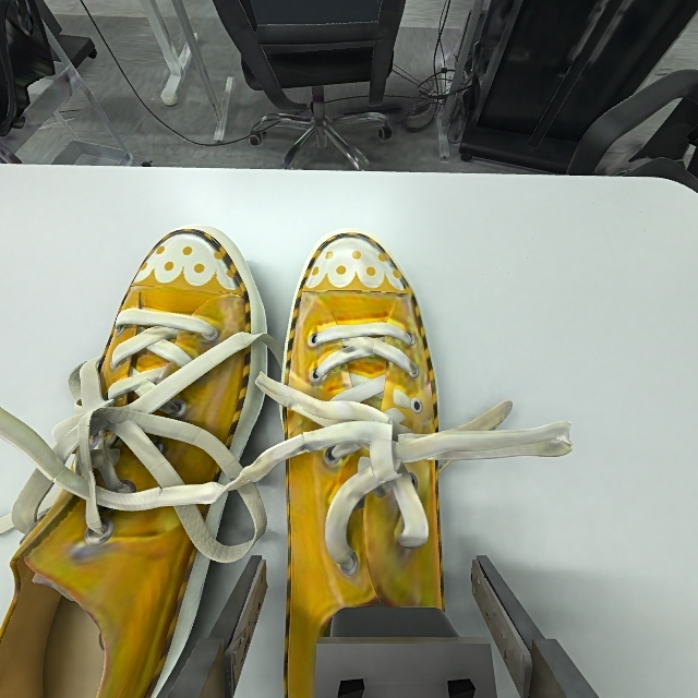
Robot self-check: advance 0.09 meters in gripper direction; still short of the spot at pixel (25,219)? yes
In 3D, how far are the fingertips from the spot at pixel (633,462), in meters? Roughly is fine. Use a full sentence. Measured at the fingertips, my distance to the spot at pixel (633,462) is 0.17 meters.
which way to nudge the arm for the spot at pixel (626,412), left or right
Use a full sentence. In this image, the spot at pixel (626,412) sits on the gripper's right.
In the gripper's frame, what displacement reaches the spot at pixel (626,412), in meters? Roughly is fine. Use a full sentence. It's 0.16 meters to the right, 0.05 meters up and 0.06 meters forward in the gripper's frame.
